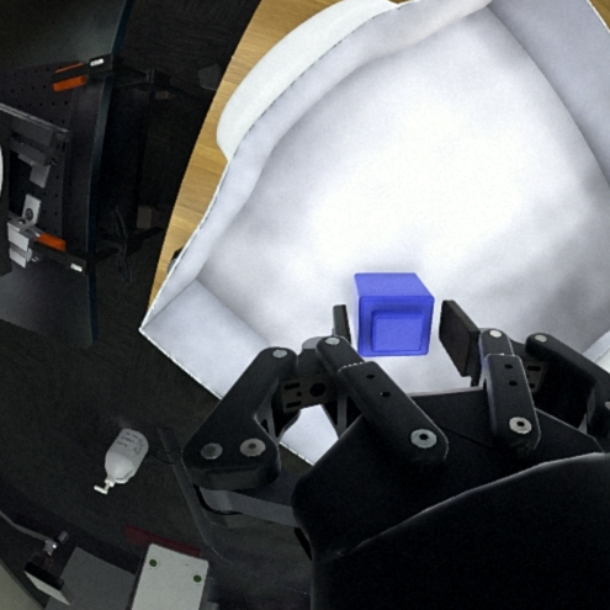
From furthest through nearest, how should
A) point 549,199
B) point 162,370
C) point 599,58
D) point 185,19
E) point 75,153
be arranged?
1. point 162,370
2. point 185,19
3. point 75,153
4. point 549,199
5. point 599,58

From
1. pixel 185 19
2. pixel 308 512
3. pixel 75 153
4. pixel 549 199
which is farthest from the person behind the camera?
pixel 185 19

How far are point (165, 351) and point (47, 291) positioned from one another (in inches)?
19.09

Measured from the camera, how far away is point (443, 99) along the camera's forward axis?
0.155m

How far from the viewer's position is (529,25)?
115 mm

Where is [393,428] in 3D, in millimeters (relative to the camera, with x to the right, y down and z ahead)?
(20, 28, 75)

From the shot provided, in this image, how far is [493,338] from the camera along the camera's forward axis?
11.7 cm

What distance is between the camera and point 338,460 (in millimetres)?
75

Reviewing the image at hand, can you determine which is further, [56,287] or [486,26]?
[56,287]

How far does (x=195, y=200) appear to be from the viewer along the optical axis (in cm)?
40.2

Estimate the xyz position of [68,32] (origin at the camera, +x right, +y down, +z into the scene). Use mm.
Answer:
(-342, -383, 311)

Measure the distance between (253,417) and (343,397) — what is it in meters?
0.028

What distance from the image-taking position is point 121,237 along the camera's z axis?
0.496 meters

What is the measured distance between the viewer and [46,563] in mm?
392

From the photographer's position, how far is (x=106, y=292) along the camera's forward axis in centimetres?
126.5

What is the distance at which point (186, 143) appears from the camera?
1.038 meters

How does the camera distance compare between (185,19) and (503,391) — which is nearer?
(503,391)

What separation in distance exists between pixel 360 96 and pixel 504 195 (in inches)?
3.87

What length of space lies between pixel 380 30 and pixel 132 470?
1766 millimetres

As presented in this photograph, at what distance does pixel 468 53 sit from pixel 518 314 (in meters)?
0.163

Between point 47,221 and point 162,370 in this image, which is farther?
point 162,370

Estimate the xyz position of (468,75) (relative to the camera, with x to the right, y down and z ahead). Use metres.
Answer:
(0.088, -0.125, 0.148)
